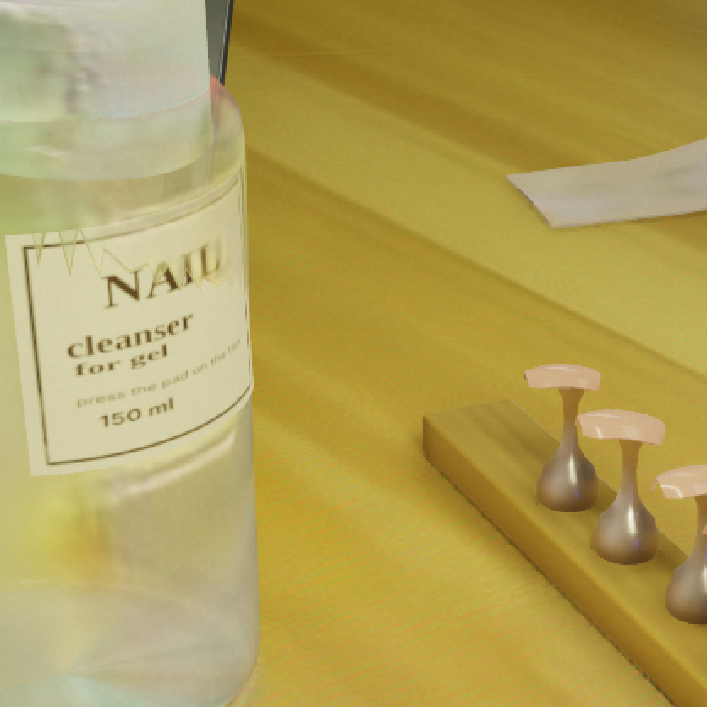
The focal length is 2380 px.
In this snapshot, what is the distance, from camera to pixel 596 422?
14.37 inches

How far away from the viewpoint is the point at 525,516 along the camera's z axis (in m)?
0.391

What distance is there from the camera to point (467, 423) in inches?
16.61

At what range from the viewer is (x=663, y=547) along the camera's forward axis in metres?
0.379

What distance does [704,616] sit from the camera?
35.5cm

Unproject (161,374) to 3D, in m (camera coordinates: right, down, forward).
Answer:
(-0.025, 0.003, 0.316)

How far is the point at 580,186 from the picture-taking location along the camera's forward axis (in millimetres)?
556

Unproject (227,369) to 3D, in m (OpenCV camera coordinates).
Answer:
(-0.017, 0.002, 0.327)

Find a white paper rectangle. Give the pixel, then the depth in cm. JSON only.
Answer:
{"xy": [663, 176], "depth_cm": 56.1}

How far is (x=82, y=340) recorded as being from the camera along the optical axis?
0.309 meters

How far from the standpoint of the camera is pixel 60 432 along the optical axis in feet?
1.026
